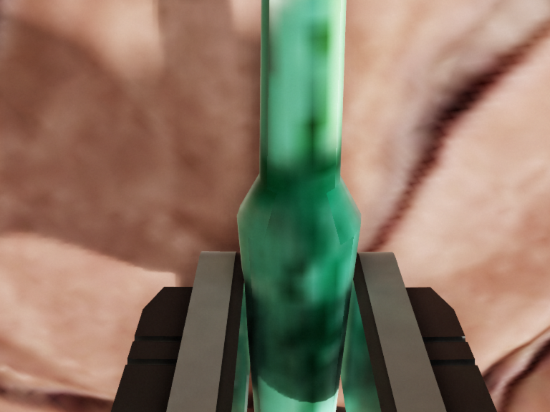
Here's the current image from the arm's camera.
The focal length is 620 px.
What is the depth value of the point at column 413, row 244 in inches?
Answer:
4.3 inches
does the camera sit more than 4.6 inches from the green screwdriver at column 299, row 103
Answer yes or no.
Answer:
no
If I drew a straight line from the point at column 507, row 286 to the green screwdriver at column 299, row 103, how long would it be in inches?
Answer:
2.6 inches
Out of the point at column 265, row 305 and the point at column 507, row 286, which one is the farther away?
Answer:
the point at column 507, row 286
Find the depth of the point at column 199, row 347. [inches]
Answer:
2.8 inches
